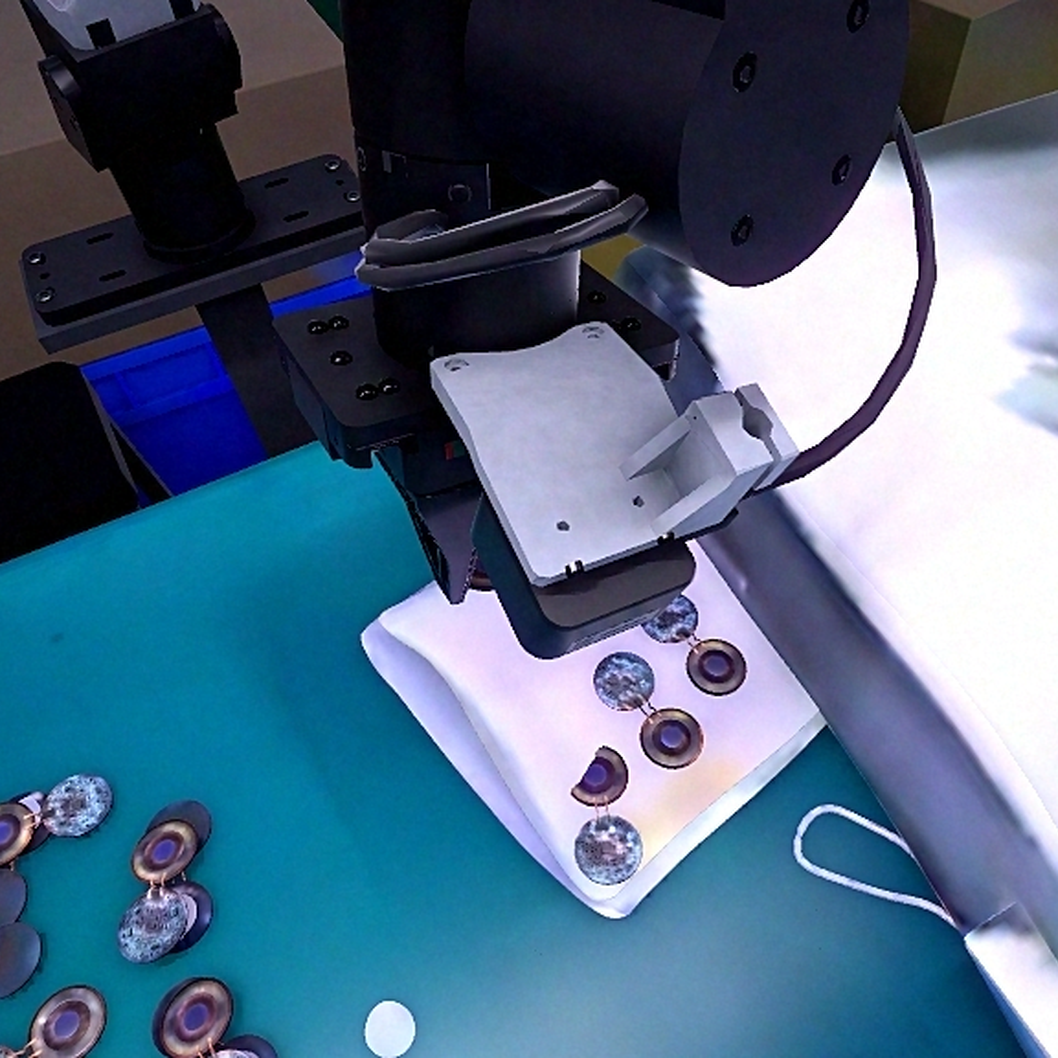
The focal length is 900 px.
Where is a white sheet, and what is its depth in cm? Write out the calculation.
Position in the image: (478, 660)
Endpoints: (473, 789), (727, 584)
Size in pixels = sqrt((727 - 473)**2 + (789 - 584)**2) = 326 px
Real size ~ 13.7 cm
Distance from the camera = focal length * real size / size in pixels = 900 * 13.7 / 326 = 37.8 cm
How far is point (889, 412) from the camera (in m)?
0.351
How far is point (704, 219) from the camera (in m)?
0.147
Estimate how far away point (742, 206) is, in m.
0.152
